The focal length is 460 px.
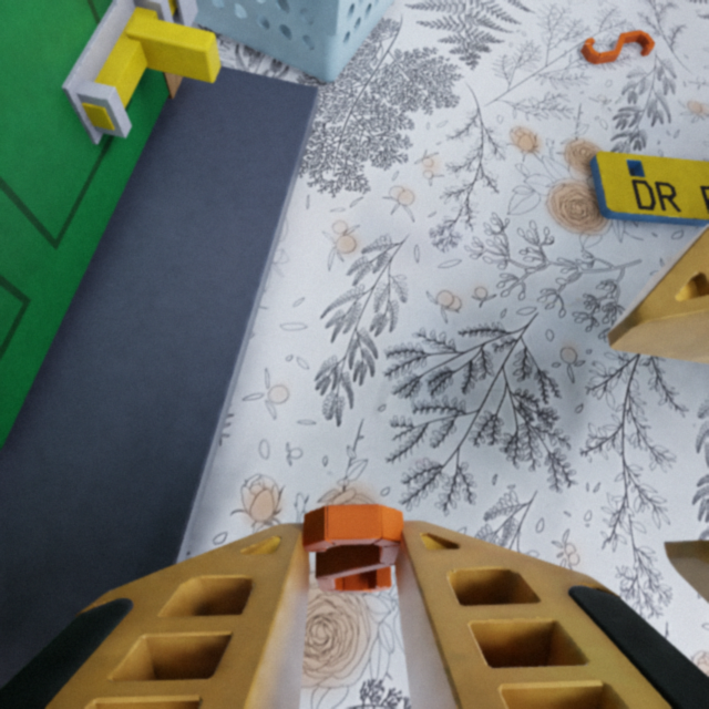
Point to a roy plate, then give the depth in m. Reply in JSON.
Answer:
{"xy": [656, 202], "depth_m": 0.268}

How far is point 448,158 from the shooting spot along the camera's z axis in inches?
10.74

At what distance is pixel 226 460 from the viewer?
0.654 ft

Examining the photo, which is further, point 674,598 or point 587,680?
point 674,598

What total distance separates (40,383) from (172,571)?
156 millimetres

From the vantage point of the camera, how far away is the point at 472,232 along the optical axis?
0.256 metres

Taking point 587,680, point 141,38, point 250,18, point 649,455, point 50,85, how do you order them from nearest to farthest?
point 587,680 → point 50,85 → point 141,38 → point 649,455 → point 250,18

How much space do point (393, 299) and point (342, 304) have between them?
2.7 cm

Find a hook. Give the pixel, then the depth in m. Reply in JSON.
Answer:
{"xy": [376, 530], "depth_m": 0.079}

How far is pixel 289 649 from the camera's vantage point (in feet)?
0.224

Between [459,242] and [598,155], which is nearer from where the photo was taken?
[459,242]

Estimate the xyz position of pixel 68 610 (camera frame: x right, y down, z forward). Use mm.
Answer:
(-101, 90, 160)

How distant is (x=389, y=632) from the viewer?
0.183 meters

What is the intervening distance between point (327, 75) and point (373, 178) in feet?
0.243

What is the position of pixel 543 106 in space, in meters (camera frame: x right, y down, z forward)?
(0.123, -0.161, 0.297)

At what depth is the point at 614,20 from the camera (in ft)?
1.104

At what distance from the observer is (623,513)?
0.686 feet

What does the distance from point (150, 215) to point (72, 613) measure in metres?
0.168

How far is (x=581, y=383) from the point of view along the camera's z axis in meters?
0.230
